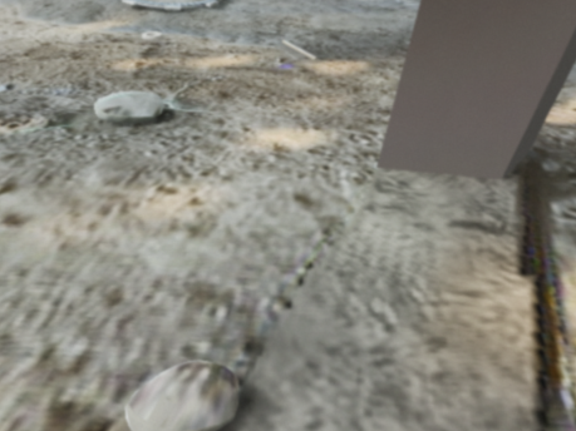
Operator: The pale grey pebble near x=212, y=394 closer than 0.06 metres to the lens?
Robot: no
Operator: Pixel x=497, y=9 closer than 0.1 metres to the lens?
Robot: no
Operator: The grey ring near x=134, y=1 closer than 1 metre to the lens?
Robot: yes
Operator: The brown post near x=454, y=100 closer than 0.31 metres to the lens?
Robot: yes
